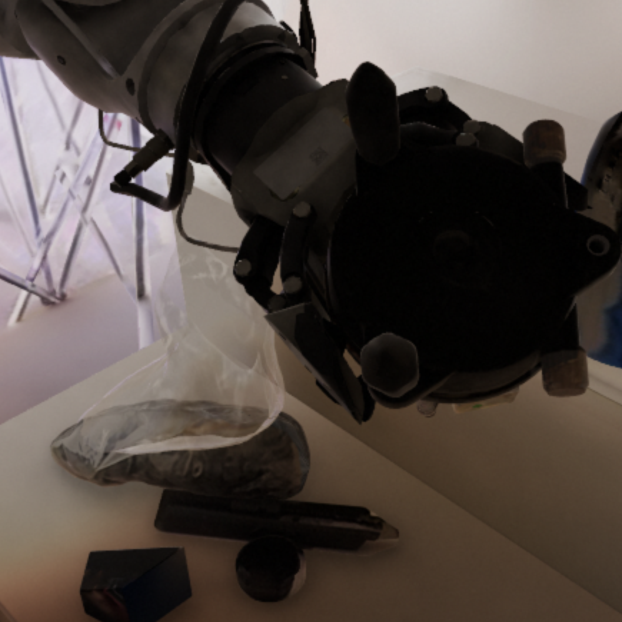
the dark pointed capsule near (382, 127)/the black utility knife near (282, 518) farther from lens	the black utility knife
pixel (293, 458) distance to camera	65.0 cm
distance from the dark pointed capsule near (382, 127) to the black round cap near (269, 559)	35.6 cm
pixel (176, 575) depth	58.1 cm
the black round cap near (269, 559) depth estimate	61.4 cm
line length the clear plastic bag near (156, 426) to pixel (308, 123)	28.6 cm
